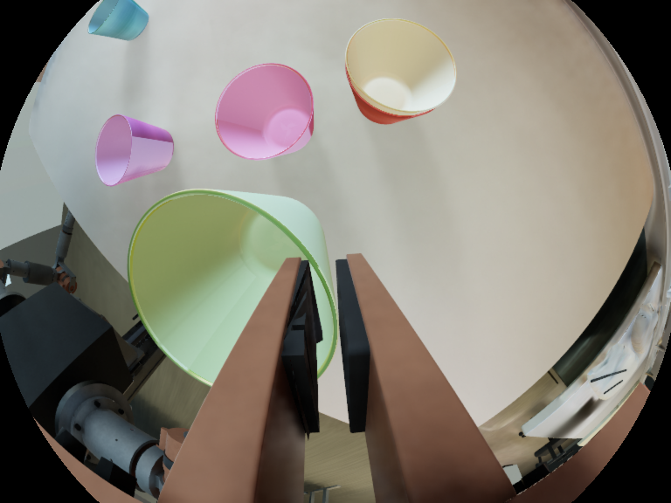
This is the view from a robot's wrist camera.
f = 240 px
In this image, the depth of the pink plastic cup at pixel 266,103 is roughly 192 millimeters.
Between the purple plastic cup at pixel 125,153 and the pale yellow plastic cup at pixel 380,61, the one more in the foreground is the pale yellow plastic cup.
The red plastic cup at pixel 394,115 lies at roughly 139 millimeters from the camera.
The distance between the camera and point 449,138 comes out to 215 millimeters.
Comparing point 542,346 with point 165,105, the object at greater depth is point 542,346.
The distance of the pale yellow plastic cup at pixel 380,61 from the red plastic cup at pixel 394,115 is about 79 millimeters.
Along the camera's viewing axis, point 357,172 is 233 millimeters out.
In camera coordinates, point 471,97 has a depth of 196 millimeters.
